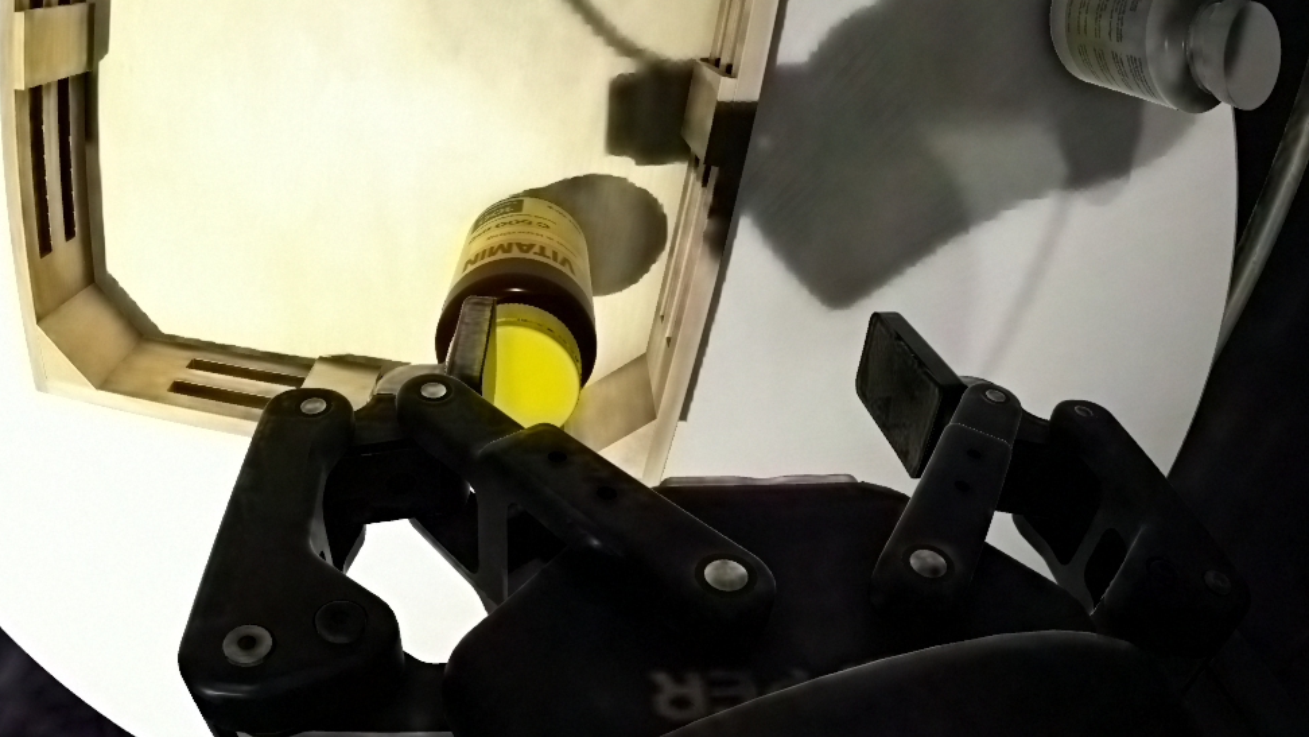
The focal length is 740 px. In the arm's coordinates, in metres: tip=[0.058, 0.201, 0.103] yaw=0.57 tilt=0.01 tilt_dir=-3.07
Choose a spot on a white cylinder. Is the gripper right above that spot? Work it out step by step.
White cylinder: pixel (1240, 47)
Spot straight below the gripper: (629, 180)
Error right in the picture ≈ 0.205 m
Error up in the picture ≈ 0.096 m
Picture right, in the arm's axes = (cos(yaw), sin(yaw)) = (cos(0.57), sin(0.57)) = (0.842, 0.540)
Picture up, in the arm's axes = (-sin(yaw), cos(yaw)) = (-0.540, 0.842)
Move = error right × picture right + error up × picture up = 0.205 × (0.842, 0.540) + 0.096 × (-0.540, 0.842) = (0.121, 0.192) m
New position = tip + move = (0.058, 0.201) + (0.121, 0.192) = (0.179, 0.393) m
Distance to move = √(0.121² + 0.192²) = 0.227 m
Lined up (within 0.02 m)? 0.227 ≥ 0.02, so no
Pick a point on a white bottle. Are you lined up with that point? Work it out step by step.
White bottle: pixel (1168, 18)
Spot straight below the gripper: (629, 180)
Error right in the picture ≈ 0.190 m
Error up in the picture ≈ 0.100 m
Picture right, in the arm's axes = (cos(yaw), sin(yaw)) = (cos(0.57), sin(0.57)) = (0.842, 0.540)
Picture up, in the arm's axes = (-sin(yaw), cos(yaw)) = (-0.540, 0.842)
Move = error right × picture right + error up × picture up = 0.190 × (0.842, 0.540) + 0.100 × (-0.540, 0.842) = (0.106, 0.187) m
New position = tip + move = (0.058, 0.201) + (0.106, 0.187) = (0.164, 0.388) m
Distance to move = √(0.106² + 0.187²) = 0.215 m
Lined up (within 0.02 m)? 0.215 ≥ 0.02, so no
